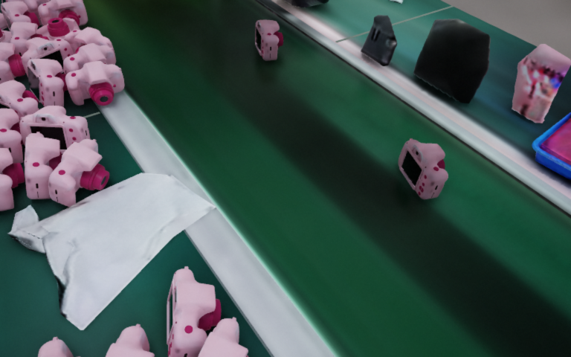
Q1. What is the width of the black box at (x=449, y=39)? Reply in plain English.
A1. Around 12.1 cm across.

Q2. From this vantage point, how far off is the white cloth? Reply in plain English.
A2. Looks like 47.3 cm.

